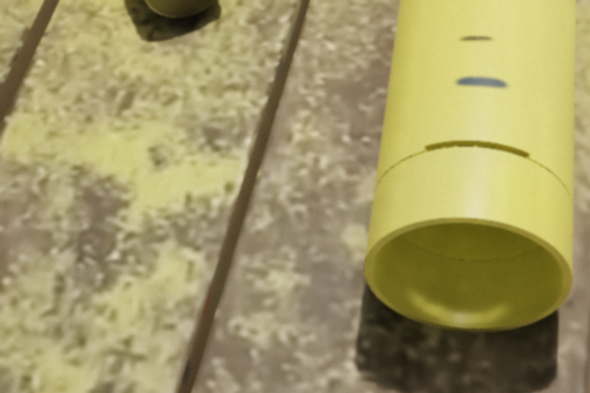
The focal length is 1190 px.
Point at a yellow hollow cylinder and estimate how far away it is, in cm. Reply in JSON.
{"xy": [425, 290], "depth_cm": 31.6}
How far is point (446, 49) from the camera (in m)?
0.31
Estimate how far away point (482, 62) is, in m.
0.30
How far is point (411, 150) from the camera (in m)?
0.29
